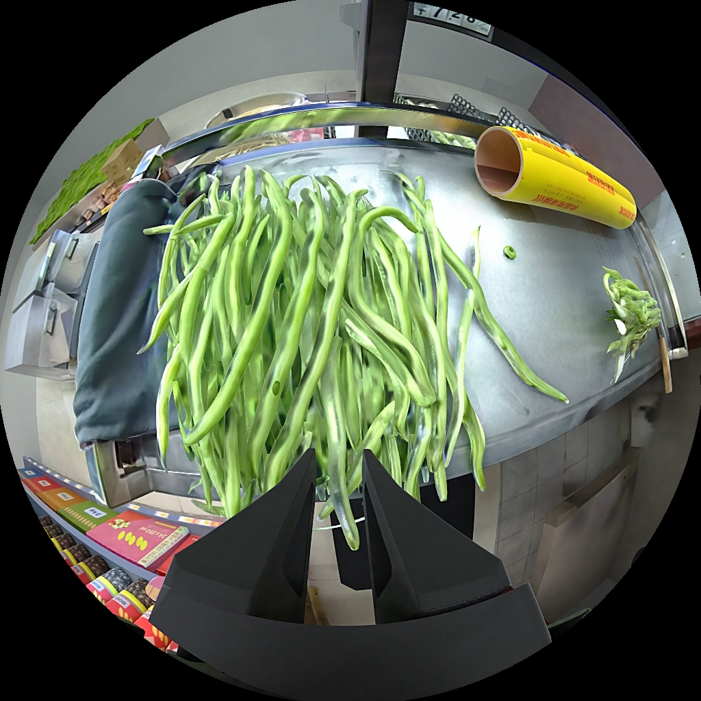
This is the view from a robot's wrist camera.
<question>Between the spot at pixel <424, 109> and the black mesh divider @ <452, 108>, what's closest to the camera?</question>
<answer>spot at pixel <424, 109></answer>
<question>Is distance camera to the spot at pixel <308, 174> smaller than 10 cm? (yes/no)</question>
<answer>No</answer>
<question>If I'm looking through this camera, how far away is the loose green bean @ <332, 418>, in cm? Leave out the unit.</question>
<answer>12.7</answer>
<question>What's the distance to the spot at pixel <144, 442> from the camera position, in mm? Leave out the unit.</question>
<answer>160</answer>
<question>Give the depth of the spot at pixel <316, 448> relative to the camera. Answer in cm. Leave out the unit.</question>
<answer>14.4</answer>
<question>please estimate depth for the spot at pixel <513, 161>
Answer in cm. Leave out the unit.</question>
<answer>20.0</answer>
